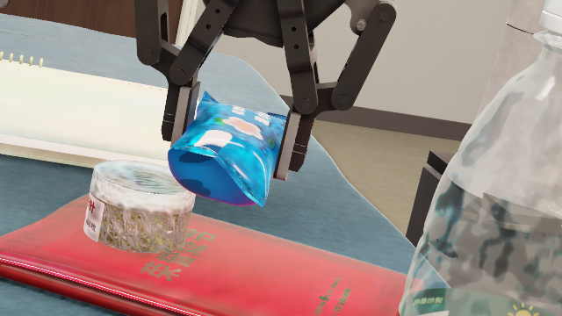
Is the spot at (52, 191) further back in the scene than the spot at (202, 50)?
Yes.
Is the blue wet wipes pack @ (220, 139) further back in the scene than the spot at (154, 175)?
No.
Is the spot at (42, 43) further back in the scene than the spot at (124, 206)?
Yes.
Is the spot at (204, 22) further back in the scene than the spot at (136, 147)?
No.
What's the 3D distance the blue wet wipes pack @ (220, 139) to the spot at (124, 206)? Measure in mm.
Roughly 96 millimetres in a straight line.
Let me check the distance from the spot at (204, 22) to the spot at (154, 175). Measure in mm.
It comes to 121 millimetres.
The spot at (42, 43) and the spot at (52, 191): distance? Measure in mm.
They're about 495 millimetres apart.
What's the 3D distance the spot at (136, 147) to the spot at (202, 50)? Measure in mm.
About 283 millimetres apart.
